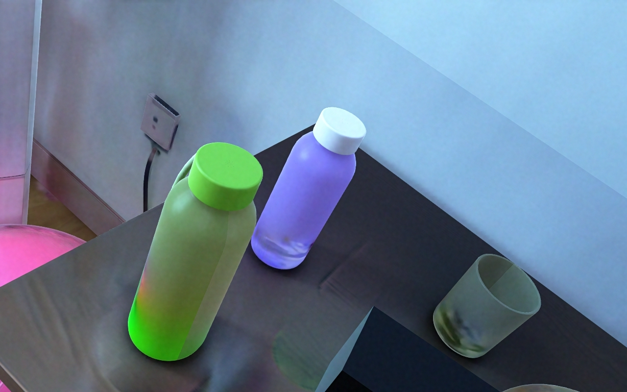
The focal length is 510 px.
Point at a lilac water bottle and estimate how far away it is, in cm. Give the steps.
Pixel: (322, 172)
Edges: (281, 172), (336, 205)
Span in the image = √((336 - 281)² + (205 - 172)²) = 64 px
True span ≈ 6.6 cm
Depth = focal length · true span / span in the image = 510 · 6.6 / 64 = 52.6 cm
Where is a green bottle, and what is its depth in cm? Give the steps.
Pixel: (178, 308)
Edges: (150, 245), (231, 281)
Span in the image = √((231 - 150)² + (281 - 245)²) = 89 px
True span ≈ 6.7 cm
Depth = focal length · true span / span in the image = 510 · 6.7 / 89 = 38.4 cm
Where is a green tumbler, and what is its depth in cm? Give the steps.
Pixel: (469, 319)
Edges: (447, 345), (522, 270)
Span in the image = √((522 - 447)² + (345 - 270)²) = 106 px
True span ≈ 12.4 cm
Depth = focal length · true span / span in the image = 510 · 12.4 / 106 = 59.7 cm
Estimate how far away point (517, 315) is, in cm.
53.6
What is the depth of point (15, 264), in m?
0.79
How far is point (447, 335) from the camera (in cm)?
58.9
